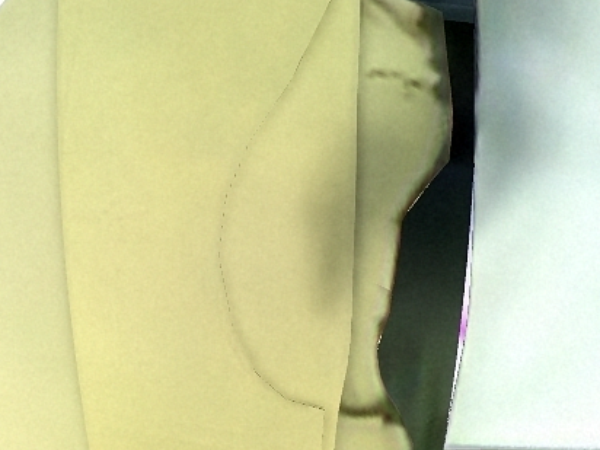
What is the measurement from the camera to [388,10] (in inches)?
10.26

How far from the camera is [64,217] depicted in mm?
318

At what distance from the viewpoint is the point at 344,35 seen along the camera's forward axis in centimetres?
26.5

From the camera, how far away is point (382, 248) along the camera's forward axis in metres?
0.290

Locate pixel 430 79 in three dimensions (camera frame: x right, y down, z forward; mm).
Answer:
(65, -73, 265)

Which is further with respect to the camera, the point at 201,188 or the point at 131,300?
the point at 131,300

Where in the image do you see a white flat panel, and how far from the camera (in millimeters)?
(565, 350), 392 millimeters

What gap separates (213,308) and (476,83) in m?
0.214

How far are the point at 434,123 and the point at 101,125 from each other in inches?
7.17

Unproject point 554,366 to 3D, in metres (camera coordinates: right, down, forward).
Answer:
(0.203, 0.108, 0.397)

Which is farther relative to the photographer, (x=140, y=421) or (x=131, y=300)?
(x=140, y=421)

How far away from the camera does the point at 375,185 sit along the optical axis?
283mm

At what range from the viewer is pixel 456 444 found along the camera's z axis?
16.83 inches

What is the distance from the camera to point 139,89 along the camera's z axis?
0.949ft

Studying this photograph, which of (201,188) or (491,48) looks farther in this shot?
(491,48)

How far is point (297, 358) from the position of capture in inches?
12.28

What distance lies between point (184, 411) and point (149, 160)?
160 millimetres

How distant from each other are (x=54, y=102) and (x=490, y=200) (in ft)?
0.931
